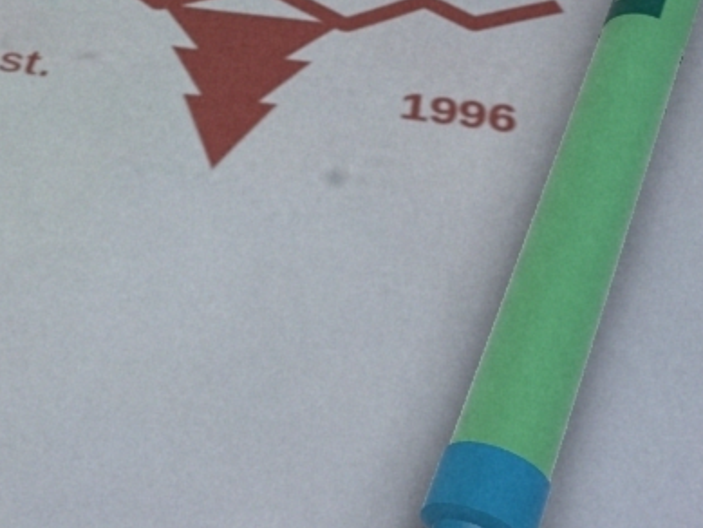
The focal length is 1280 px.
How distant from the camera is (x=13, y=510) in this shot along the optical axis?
30.7 centimetres

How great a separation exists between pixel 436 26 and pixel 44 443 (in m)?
0.18

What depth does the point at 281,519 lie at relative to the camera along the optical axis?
307 millimetres

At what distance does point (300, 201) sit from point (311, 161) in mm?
15

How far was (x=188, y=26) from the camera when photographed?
1.314ft

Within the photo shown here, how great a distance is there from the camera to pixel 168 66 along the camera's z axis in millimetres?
391

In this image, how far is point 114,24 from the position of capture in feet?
1.31

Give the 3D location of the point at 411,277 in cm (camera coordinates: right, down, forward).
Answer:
(1.6, 0.4, 34.7)

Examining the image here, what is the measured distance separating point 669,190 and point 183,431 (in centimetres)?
15.2

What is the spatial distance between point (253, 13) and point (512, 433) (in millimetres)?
174

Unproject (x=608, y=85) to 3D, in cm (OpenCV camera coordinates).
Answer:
(7.1, -4.9, 35.7)

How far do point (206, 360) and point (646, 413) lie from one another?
11.0 centimetres

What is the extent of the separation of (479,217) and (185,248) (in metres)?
0.08

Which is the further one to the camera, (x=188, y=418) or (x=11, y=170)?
(x=11, y=170)

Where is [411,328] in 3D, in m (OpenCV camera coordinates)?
(0.015, 0.017, 0.338)

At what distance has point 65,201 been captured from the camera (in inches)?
14.24

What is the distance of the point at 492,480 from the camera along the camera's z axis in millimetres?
287

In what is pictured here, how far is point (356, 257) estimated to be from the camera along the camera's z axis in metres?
0.35

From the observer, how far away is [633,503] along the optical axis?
0.31 metres
